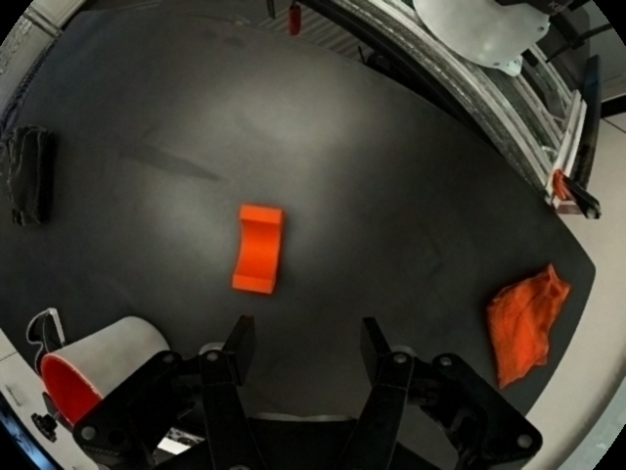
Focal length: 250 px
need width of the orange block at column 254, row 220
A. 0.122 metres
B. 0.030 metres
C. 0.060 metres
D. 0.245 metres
B
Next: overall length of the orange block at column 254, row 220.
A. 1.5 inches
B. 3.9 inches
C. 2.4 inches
C
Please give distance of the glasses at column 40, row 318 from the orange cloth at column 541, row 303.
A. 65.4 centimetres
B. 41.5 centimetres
A
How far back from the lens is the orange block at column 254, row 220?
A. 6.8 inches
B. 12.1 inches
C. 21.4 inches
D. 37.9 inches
A
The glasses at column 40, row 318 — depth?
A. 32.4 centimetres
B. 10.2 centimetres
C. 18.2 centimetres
C
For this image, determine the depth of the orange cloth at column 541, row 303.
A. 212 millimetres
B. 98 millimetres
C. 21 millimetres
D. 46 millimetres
A
